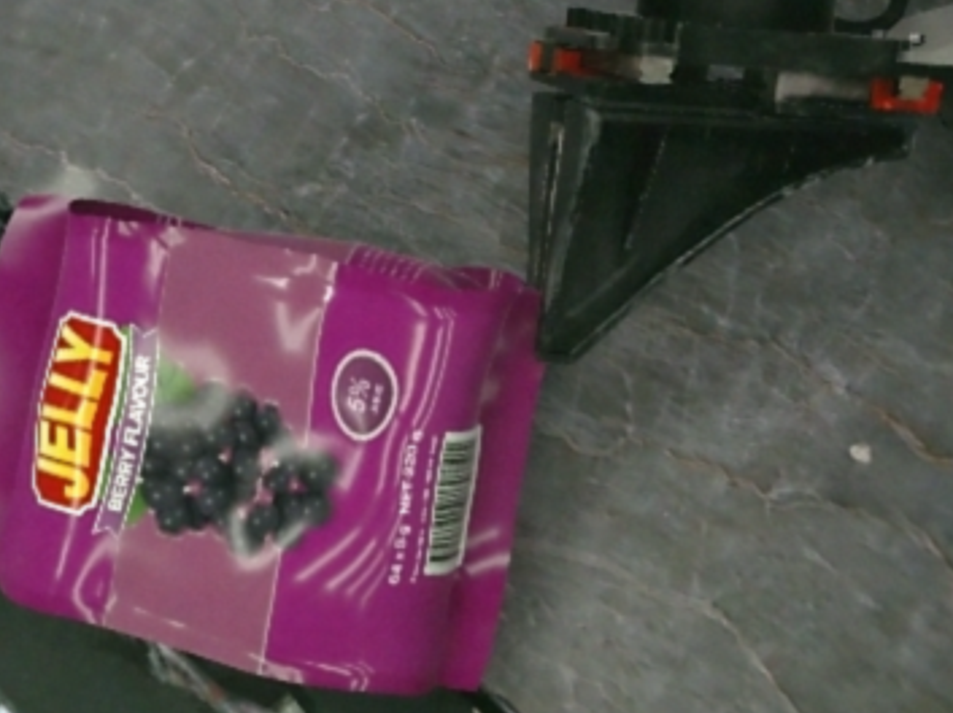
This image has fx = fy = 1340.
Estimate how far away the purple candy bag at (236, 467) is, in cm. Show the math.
Physical span ≈ 13.4 cm
Opposite edges: (200, 655), (283, 232)
Span in the image = √((283 - 200)² + (655 - 232)²) = 431 px
Distance = focal length · physical span / span in the image = 1340 · 13.4 / 431 = 41.7 cm
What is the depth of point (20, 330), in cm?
44.2
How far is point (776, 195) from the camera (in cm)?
38.7
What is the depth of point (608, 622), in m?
0.459
